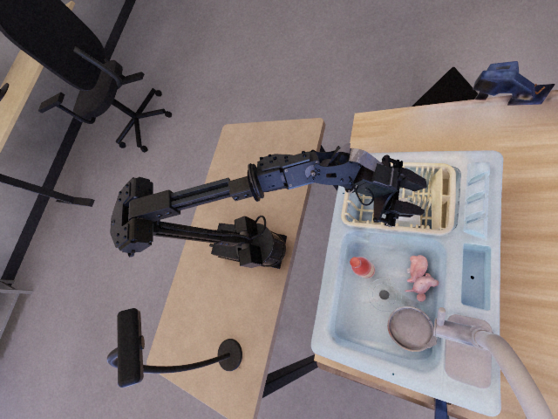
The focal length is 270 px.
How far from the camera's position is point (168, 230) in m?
0.455

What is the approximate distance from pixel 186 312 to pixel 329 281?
48.0cm

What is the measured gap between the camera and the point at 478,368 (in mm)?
366

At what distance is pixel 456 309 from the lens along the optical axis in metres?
0.406

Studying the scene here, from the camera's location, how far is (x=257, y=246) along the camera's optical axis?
0.609m

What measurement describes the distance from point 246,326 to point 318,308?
261mm

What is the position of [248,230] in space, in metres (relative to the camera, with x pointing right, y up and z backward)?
(-0.068, -0.045, -0.595)

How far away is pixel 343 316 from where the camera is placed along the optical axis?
528 millimetres

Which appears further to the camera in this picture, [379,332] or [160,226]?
[379,332]

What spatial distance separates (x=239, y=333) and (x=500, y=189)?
24.48 inches

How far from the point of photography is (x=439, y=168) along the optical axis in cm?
47.5

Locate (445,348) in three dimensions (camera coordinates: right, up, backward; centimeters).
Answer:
(24.4, -20.5, -39.6)

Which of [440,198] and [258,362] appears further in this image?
[258,362]

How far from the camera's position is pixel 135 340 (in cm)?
35.8

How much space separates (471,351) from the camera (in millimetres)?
375

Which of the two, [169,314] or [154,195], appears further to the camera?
[169,314]

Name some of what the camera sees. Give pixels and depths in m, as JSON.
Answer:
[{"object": "yellow dish rack", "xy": [444, 182], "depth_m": 0.499}, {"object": "pink plush toy", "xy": [419, 260], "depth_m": 0.485}, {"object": "gray faucet spout", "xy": [535, 409], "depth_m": 0.231}, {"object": "blue clamp", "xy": [486, 86], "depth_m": 0.513}]

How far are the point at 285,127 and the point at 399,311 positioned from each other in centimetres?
58.9
